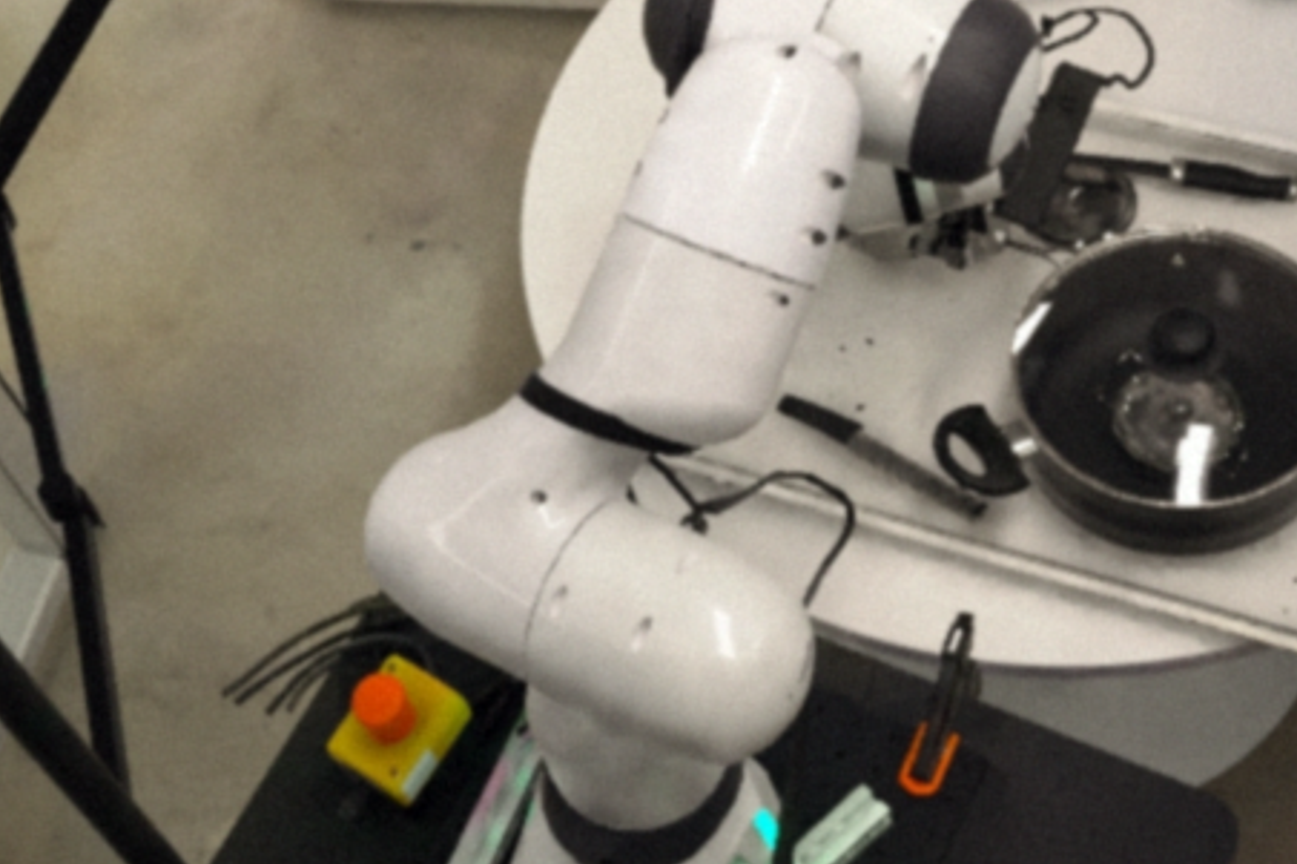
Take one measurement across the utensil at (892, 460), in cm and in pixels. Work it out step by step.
Physical size ≈ 19.7 cm
Edge pixels: (783, 396), (986, 516)
Size in pixels = √((986 - 783)² + (516 - 396)²) = 236 px
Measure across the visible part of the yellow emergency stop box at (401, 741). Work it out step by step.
Physical size ≈ 11.2 cm
Edge pixels: (347, 820), (442, 683)
Size in pixels = √((442 - 347)² + (820 - 683)²) = 167 px
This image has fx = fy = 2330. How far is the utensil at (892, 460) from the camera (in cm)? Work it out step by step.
Depth = focal length × physical size / size in pixels = 2330 × 19.7 / 236 = 194.5 cm
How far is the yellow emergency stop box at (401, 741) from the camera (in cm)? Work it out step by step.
Depth = focal length × physical size / size in pixels = 2330 × 11.2 / 167 = 156.3 cm
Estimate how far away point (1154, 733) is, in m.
2.42
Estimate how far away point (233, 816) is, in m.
2.58
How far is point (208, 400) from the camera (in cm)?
290.3
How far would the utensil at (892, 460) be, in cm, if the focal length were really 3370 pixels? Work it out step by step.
Depth = focal length × physical size / size in pixels = 3370 × 19.7 / 236 = 281.3 cm
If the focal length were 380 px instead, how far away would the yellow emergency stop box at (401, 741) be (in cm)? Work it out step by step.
Depth = focal length × physical size / size in pixels = 380 × 11.2 / 167 = 25.5 cm
